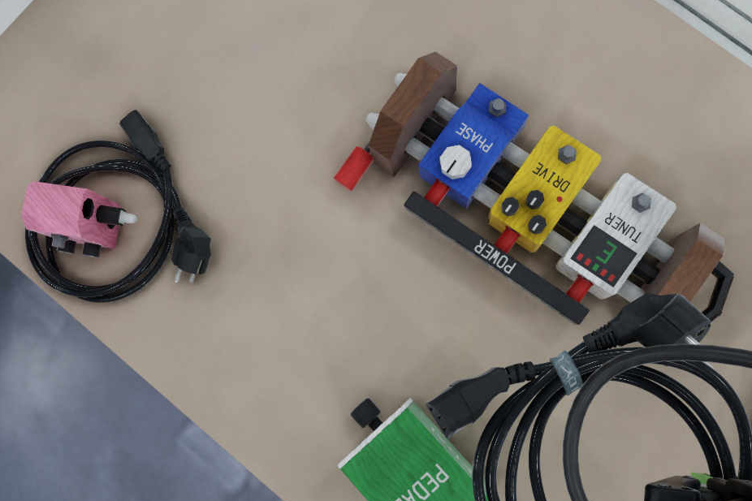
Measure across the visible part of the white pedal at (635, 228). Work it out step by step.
Real size ≈ 10.3 cm
Opposite edges: (590, 292), (660, 194)
Size in the image = √((660 − 590)² + (292 − 194)²) = 120 px
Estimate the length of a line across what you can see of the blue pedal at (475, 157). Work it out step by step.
Real size ≈ 10.0 cm
Opposite edges: (448, 196), (512, 104)
Size in the image = √((512 − 448)² + (196 − 104)²) = 112 px
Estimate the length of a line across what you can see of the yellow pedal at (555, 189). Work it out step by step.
Real size ≈ 10.2 cm
Opposite edges: (519, 244), (585, 146)
Size in the image = √((585 − 519)² + (244 − 146)²) = 118 px
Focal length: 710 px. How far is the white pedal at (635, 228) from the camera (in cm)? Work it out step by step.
Depth = focal length × real size / size in the image = 710 × 10.3 / 120 = 60.9 cm
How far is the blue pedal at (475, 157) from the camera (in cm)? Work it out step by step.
Depth = focal length × real size / size in the image = 710 × 10.0 / 112 = 63.4 cm
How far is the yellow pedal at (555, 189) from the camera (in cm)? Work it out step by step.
Depth = focal length × real size / size in the image = 710 × 10.2 / 118 = 61.4 cm
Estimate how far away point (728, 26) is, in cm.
81.6
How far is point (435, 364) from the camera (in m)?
0.67
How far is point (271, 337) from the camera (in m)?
0.68
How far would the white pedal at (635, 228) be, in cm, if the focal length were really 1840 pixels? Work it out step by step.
Depth = focal length × real size / size in the image = 1840 × 10.3 / 120 = 157.9 cm
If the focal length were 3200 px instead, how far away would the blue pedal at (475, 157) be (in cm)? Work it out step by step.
Depth = focal length × real size / size in the image = 3200 × 10.0 / 112 = 285.7 cm
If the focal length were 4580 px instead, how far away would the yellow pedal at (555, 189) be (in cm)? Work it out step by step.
Depth = focal length × real size / size in the image = 4580 × 10.2 / 118 = 395.9 cm
